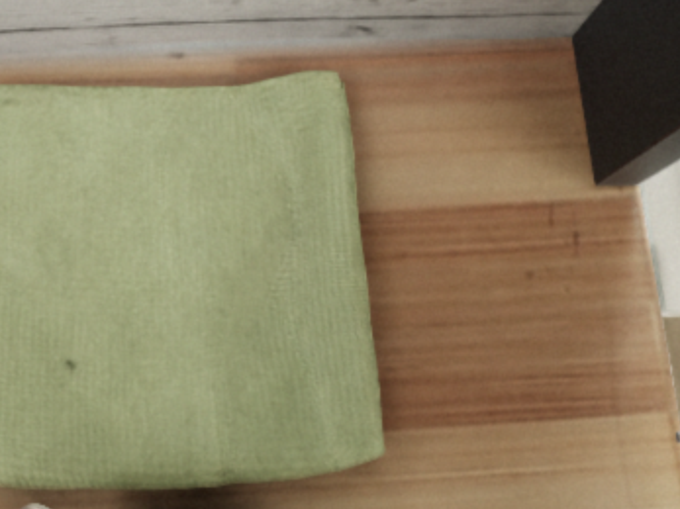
<question>So how far away from us is the spot at x=453, y=185 in this picture (millimetres)?</question>
<answer>195 mm from the camera.</answer>
<question>What distance is the green cloth seen at x=124, y=335 from the camera at (millimetres)?</question>
<answer>The camera is 168 mm from the green cloth seen at x=124, y=335.</answer>
<question>Please report the distance between the lens and the spot at x=51, y=494. (in millimetres)</question>
<answer>The spot at x=51, y=494 sits about 165 mm away.</answer>
<question>Along the viewing direction, how far away is the spot at x=432, y=155 (millimetres)?</question>
<answer>Looks like 197 mm.</answer>
<question>Between the spot at x=81, y=449 and the spot at x=398, y=306, which is at greater depth?</question>
<answer>Farther: the spot at x=398, y=306</answer>
